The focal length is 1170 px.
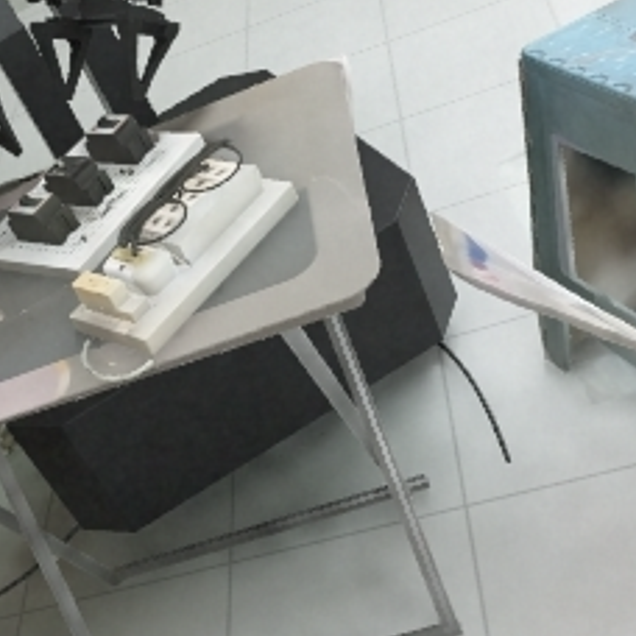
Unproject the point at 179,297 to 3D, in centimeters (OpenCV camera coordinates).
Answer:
(-11.1, -1.7, 92.9)

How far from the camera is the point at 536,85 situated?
1293 mm

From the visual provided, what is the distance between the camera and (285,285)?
0.92 metres

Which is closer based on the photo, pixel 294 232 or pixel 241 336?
pixel 241 336

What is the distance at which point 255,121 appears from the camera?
114.0cm

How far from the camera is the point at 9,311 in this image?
3.420 feet

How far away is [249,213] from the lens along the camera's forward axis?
0.98m

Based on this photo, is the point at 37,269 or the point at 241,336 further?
the point at 37,269

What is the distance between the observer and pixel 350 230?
0.95m

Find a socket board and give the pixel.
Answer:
(224, 230)

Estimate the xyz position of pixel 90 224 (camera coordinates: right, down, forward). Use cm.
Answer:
(-21.3, -8.7, 107.8)

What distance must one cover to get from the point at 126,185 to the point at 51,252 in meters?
0.10

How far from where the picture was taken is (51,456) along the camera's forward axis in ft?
4.70

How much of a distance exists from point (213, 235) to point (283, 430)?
1.985 ft

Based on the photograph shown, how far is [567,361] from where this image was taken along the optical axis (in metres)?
1.50

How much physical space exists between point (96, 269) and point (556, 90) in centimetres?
53.5

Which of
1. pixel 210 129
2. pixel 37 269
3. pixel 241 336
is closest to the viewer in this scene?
pixel 241 336

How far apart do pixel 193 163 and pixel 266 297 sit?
0.483 ft
